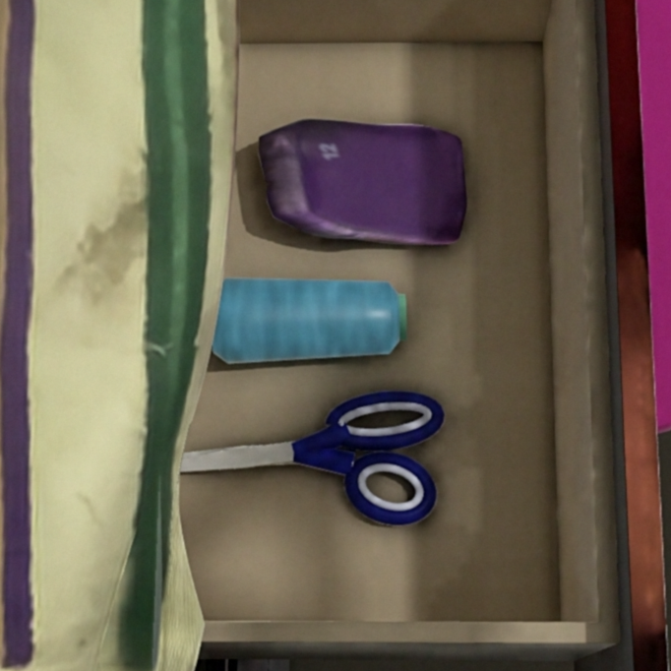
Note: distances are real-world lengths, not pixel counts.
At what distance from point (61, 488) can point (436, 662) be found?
0.857 m

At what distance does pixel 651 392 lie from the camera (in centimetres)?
70.7

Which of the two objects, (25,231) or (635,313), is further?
(635,313)

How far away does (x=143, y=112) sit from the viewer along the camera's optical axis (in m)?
0.666

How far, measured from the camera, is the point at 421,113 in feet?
3.160

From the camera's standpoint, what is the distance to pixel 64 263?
0.648 meters

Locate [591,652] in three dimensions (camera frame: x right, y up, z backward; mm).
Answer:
(136, -168, -794)

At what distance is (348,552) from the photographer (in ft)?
2.929

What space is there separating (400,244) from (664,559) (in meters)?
0.628

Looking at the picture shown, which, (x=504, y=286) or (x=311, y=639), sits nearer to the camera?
(x=311, y=639)

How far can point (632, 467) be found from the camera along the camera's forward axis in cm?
69.8

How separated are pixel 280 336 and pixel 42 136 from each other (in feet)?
0.836

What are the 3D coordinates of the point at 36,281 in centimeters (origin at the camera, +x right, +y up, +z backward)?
(-12.9, 2.3, -64.6)

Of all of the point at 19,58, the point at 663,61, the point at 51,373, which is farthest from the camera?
the point at 663,61

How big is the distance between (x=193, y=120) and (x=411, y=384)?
0.975 ft

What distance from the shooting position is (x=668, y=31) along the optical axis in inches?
46.99

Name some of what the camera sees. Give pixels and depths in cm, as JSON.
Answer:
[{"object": "blue thread spool", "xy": [290, 312], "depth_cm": 88.1}, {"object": "blue scissors", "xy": [324, 441], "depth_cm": 89.5}, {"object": "purple rounded packet", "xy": [352, 186], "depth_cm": 91.8}]

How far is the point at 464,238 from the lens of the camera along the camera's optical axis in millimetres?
940
